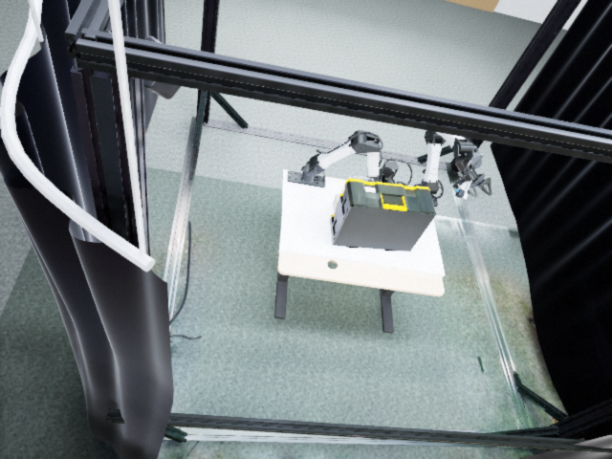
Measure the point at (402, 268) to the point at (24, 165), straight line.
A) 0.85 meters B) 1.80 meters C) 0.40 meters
B) 1.80 meters

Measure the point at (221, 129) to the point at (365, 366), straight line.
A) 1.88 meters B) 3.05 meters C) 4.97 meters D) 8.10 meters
A) 1.88 meters

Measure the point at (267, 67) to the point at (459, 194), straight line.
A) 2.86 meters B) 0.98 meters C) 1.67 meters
C) 1.67 meters

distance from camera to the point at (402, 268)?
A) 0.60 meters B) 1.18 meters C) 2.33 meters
C) 2.33 meters

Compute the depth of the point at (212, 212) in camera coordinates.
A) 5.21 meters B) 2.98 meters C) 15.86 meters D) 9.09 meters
B) 2.98 meters

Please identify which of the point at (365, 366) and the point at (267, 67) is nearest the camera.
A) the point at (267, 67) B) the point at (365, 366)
A) the point at (267, 67)

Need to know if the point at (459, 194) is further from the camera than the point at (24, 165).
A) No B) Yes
B) Yes

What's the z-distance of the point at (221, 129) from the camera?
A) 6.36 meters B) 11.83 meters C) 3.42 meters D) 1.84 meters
C) 3.42 meters

